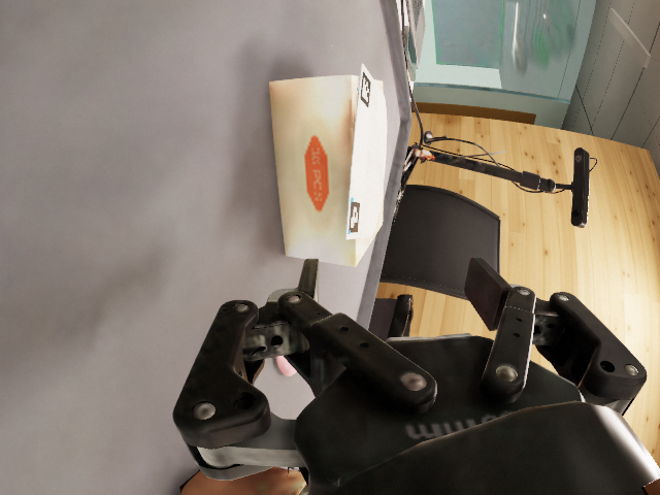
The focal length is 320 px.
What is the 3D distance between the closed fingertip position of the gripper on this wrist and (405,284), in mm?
831

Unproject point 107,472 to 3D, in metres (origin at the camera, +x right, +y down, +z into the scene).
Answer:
(-0.107, 0.109, 0.102)

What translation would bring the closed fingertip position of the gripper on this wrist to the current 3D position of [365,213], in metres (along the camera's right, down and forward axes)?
(-0.007, -0.034, 0.063)

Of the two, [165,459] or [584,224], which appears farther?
[584,224]

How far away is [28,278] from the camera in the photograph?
0.249 feet

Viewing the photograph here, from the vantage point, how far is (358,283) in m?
0.49

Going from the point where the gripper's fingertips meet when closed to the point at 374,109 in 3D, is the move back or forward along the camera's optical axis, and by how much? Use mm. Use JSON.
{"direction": "forward", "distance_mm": 54}

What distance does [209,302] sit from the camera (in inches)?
6.93

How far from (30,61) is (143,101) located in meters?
0.06

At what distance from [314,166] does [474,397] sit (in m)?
0.18

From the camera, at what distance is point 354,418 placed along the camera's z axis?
0.07 meters

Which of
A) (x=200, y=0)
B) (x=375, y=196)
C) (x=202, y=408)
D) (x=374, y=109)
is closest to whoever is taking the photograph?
(x=202, y=408)

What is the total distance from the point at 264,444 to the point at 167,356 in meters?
0.10

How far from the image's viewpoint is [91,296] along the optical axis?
103mm

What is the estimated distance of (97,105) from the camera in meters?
0.09

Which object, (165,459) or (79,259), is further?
(165,459)

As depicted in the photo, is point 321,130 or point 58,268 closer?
point 58,268

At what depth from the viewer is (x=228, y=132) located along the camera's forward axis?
0.17 meters

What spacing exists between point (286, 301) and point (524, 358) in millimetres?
80

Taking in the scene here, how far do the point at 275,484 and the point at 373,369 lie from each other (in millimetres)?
145

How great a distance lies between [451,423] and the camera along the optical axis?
6.4 cm

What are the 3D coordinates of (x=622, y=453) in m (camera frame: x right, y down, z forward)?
(0.042, 0.029, 0.026)

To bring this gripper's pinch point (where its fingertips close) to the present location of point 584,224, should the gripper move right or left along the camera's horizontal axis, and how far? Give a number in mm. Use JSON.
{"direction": "right", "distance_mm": 498}

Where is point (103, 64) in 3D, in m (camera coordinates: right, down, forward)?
(-0.087, -0.071, 0.089)

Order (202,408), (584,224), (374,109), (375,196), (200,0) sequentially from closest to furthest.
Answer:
(202,408) → (200,0) → (374,109) → (375,196) → (584,224)

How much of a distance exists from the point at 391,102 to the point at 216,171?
0.50 meters

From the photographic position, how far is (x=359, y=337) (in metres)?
0.09
